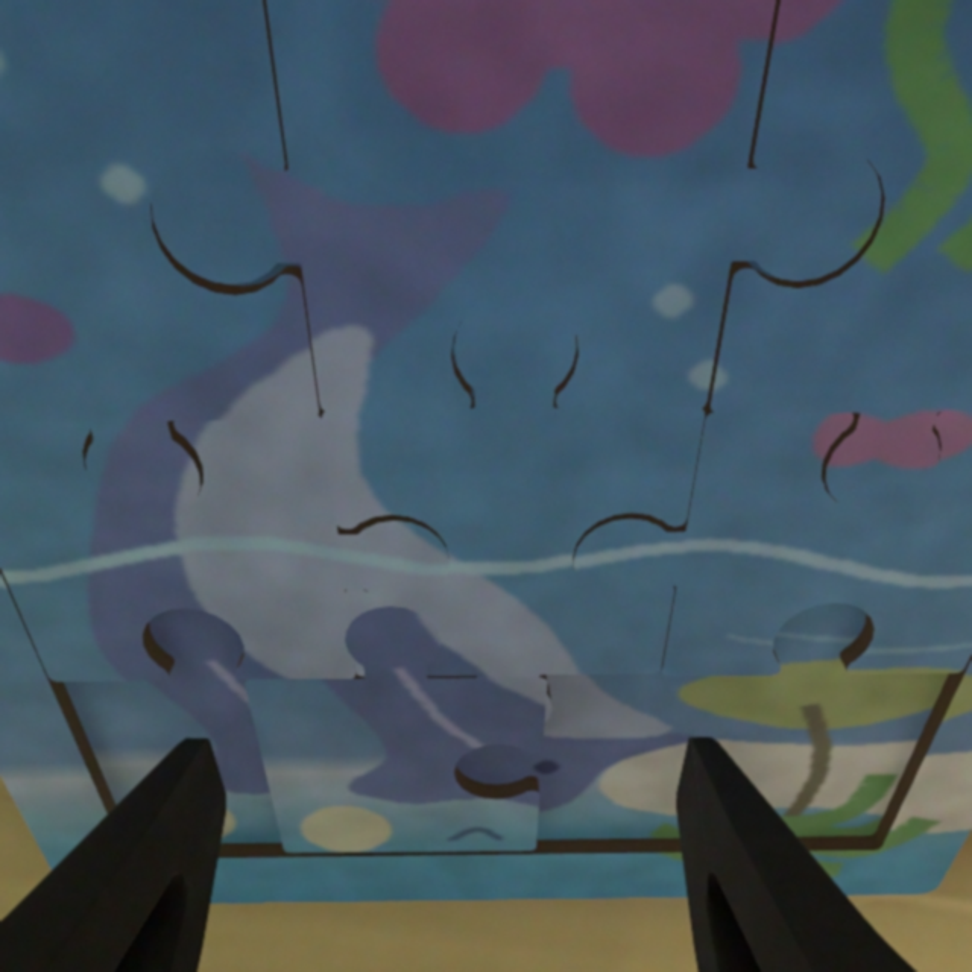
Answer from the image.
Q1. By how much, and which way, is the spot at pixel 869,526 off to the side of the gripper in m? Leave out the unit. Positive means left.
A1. -0.049

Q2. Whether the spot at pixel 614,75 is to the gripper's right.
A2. Yes.

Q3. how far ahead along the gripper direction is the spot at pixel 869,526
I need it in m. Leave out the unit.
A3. 0.008

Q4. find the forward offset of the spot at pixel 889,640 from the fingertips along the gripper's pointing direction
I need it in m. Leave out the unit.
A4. 0.008

